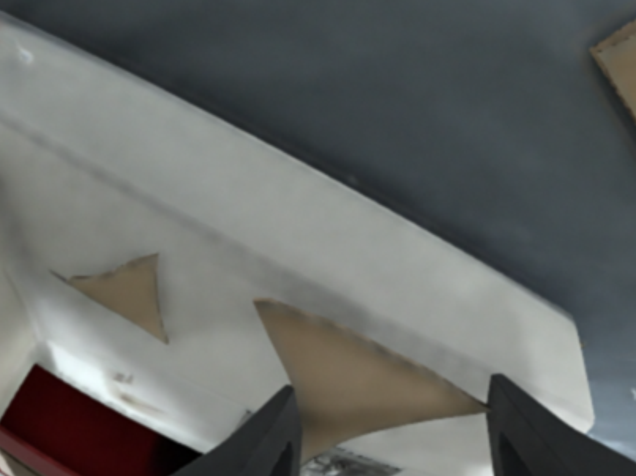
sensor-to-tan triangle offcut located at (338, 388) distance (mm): 105
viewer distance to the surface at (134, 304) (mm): 153
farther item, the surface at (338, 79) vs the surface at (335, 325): surface at (338, 79)
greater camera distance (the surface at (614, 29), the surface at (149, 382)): surface at (149, 382)
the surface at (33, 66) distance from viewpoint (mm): 138
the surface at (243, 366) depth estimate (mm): 162
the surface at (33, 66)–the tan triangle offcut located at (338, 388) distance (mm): 155
